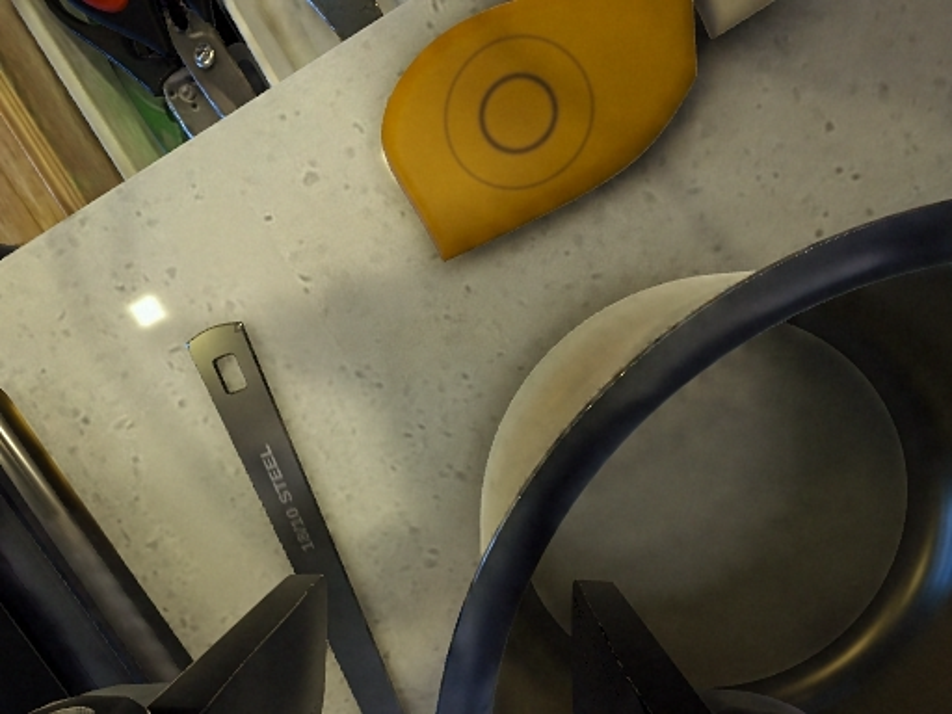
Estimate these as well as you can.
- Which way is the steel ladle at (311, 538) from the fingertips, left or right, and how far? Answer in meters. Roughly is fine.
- Left by 0.05 m
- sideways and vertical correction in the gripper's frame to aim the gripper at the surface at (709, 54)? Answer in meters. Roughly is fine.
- Right by 0.08 m; up by 0.15 m
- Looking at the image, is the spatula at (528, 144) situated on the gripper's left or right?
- Right
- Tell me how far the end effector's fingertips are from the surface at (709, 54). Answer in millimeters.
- Approx. 182 mm
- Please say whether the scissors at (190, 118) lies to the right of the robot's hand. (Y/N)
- N
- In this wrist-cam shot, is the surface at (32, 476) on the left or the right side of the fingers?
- Left
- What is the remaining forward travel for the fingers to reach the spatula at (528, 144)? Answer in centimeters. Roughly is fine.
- Approx. 7 cm
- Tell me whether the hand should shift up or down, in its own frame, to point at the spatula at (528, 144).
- Up
